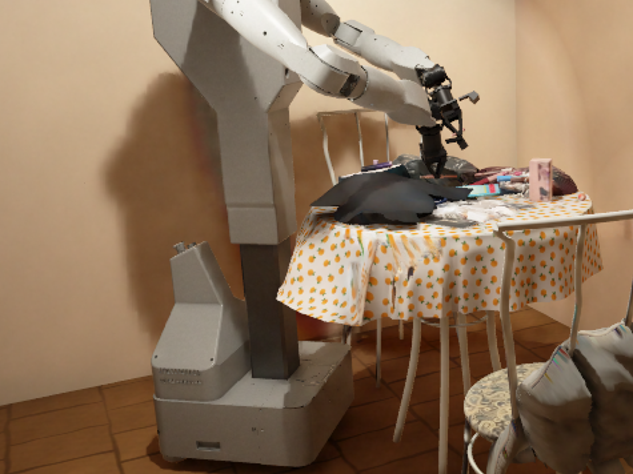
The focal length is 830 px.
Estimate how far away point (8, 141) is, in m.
2.853
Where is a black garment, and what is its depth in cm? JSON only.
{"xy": [376, 192], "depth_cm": 221.9}
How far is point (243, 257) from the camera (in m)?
2.498
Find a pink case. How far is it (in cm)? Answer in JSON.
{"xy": [536, 192], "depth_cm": 233.5}
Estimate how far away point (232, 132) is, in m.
2.370
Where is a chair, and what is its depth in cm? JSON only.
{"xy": [483, 417], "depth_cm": 180.1}
